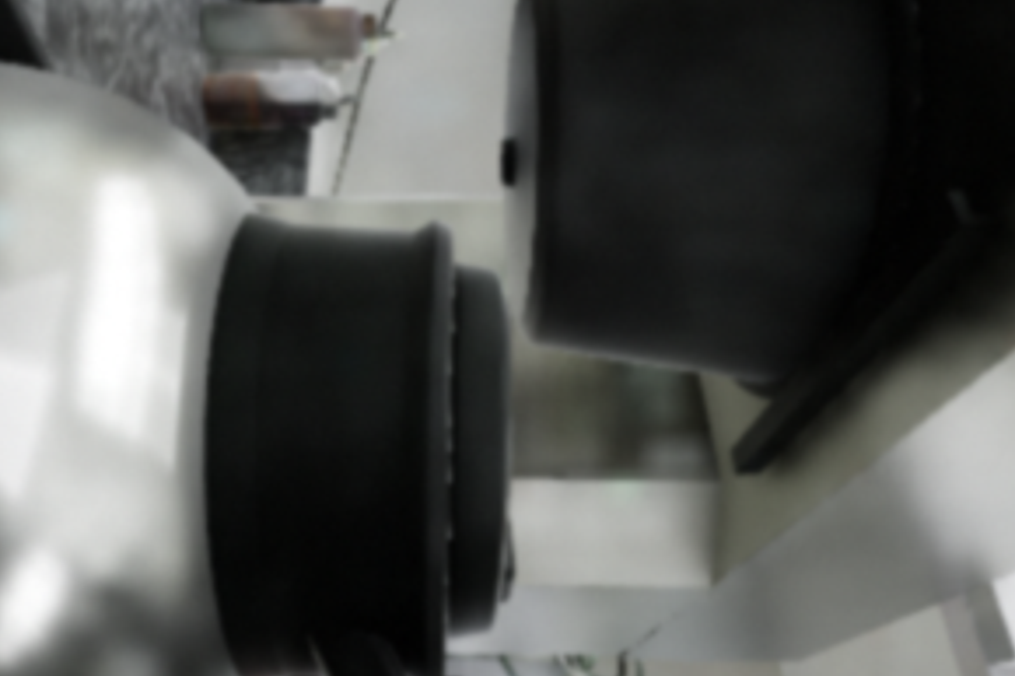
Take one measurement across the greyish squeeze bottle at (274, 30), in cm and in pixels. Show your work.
Real span ≈ 20.9 cm
Endpoints: (199, 28), (405, 35)
Apparent span = √((405 - 199)² + (35 - 28)²) = 206 px
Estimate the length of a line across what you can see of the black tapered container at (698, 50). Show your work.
Real span ≈ 11.2 cm
Endpoints: (515, 15), (919, 92)
Apparent span = √((919 - 515)² + (92 - 15)²) = 411 px
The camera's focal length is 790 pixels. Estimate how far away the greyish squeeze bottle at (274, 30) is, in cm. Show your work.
Distance from the camera = focal length × real span / apparent span = 790 × 20.9 / 206 = 80.2 cm
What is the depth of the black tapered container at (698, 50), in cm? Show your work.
Distance from the camera = focal length × real span / apparent span = 790 × 11.2 / 411 = 21.5 cm
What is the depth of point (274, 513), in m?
0.13
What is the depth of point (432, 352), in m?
0.13
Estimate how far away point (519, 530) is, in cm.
33.0
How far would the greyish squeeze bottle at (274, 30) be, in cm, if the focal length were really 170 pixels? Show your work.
Distance from the camera = focal length × real span / apparent span = 170 × 20.9 / 206 = 17.2 cm
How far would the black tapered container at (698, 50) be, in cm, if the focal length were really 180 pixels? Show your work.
Distance from the camera = focal length × real span / apparent span = 180 × 11.2 / 411 = 4.9 cm
